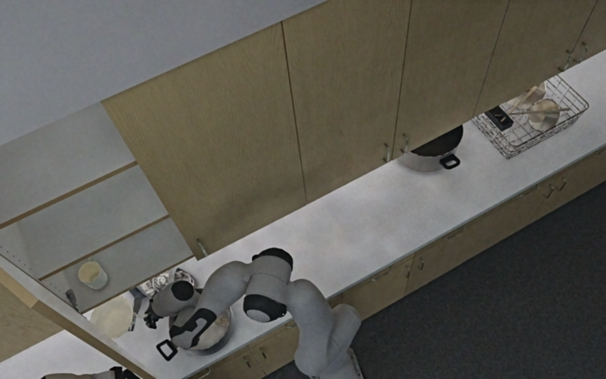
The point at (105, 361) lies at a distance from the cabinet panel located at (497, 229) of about 6.5ft.
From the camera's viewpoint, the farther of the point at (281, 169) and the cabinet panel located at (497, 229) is the cabinet panel located at (497, 229).
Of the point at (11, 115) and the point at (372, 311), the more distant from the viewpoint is the point at (372, 311).
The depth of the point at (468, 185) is 8.0ft.
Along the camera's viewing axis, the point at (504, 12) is 5.7ft out.
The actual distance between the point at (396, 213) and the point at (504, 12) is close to 3.2ft.
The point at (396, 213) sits 7.9ft from the camera.
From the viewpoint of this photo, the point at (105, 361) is 7.1ft away.
